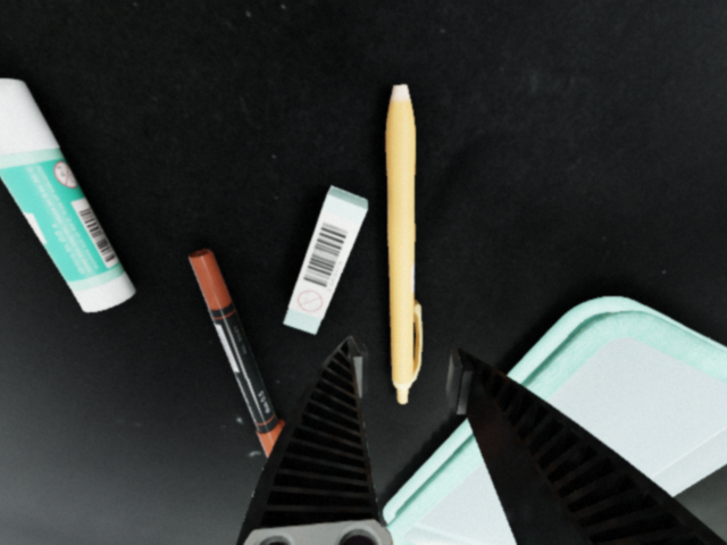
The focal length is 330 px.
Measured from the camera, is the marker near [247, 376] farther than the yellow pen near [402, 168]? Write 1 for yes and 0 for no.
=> 1
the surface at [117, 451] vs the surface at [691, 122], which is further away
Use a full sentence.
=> Of the two, the surface at [117, 451] and the surface at [691, 122], the farther is the surface at [117, 451].
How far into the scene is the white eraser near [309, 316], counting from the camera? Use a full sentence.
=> From the look of it, the white eraser near [309, 316] is 13.4 cm from the camera.
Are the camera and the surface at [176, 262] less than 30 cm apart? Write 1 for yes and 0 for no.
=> 1
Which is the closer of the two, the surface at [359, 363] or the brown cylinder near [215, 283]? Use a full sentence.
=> The nearer to the camera, of the surface at [359, 363] and the brown cylinder near [215, 283], is the surface at [359, 363].
